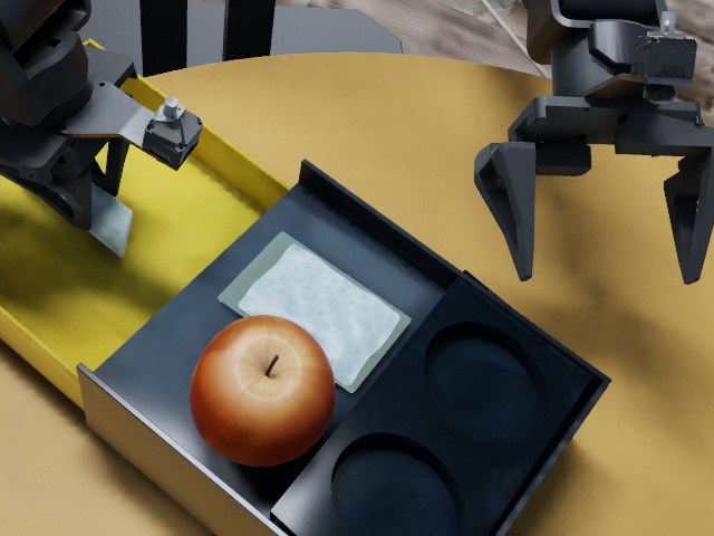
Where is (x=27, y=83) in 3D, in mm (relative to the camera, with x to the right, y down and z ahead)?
(-180, -101, 554)

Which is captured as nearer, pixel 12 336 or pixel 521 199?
pixel 521 199

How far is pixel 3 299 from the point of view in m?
0.666

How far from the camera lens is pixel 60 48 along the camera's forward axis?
1.854 ft

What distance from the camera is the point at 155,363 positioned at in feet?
1.962

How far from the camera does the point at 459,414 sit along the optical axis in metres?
0.604

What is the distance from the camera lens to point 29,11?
539 mm

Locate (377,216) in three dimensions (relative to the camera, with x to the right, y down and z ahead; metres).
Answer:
(0.013, -0.033, 0.651)

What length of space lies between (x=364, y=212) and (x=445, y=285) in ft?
0.232

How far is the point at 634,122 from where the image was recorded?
583mm

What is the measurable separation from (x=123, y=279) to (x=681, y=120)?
0.373m

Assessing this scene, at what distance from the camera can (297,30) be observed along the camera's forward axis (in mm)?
1533

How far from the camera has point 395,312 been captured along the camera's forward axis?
0.634 metres

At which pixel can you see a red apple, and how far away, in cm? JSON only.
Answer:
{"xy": [275, 392], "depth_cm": 52.7}

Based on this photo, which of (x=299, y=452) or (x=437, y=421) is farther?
(x=437, y=421)

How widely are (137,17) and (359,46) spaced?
33.2 centimetres

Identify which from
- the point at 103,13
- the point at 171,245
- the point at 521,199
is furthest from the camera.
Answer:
the point at 103,13

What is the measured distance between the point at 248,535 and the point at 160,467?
0.068 m
